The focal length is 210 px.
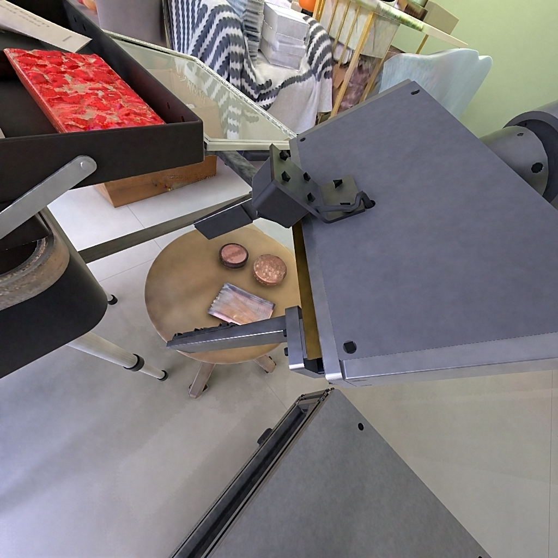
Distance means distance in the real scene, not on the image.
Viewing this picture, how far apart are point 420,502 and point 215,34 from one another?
1420mm

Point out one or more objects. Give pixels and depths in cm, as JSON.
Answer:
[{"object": "round powder compact", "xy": [232, 250], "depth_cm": 43.9}]

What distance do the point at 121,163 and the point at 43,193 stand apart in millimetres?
46

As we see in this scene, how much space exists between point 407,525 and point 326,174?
42.8cm

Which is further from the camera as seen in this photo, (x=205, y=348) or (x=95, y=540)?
(x=95, y=540)

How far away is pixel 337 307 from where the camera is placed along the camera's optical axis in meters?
0.082

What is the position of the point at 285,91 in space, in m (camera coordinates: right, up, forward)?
(0.035, 0.964, 1.088)

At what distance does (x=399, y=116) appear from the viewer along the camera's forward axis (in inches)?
4.67

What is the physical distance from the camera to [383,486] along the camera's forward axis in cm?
28.6

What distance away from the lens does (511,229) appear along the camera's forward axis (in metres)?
0.070

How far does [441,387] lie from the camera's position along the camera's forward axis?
2.851ft

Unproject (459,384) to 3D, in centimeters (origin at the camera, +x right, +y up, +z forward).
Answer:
(76.9, -44.9, 89.8)

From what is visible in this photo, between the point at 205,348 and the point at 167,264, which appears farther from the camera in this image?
the point at 167,264

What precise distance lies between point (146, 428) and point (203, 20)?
1419 millimetres

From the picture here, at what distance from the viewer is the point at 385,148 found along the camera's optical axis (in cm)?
11.2

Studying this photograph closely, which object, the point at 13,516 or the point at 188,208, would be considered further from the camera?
the point at 188,208

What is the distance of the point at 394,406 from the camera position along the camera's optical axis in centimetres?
77.7

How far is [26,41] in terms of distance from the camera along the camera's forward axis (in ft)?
0.574
